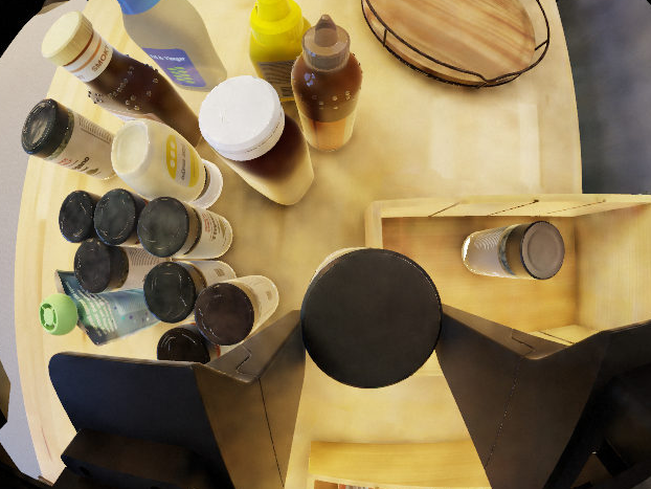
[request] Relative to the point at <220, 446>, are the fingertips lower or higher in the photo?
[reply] higher
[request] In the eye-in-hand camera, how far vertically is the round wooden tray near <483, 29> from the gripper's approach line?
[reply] 228 millimetres up
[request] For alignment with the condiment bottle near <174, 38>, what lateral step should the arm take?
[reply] 142 millimetres to the left
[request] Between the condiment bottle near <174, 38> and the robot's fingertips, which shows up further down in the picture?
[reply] the robot's fingertips
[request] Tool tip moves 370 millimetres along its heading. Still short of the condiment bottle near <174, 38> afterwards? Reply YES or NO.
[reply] NO
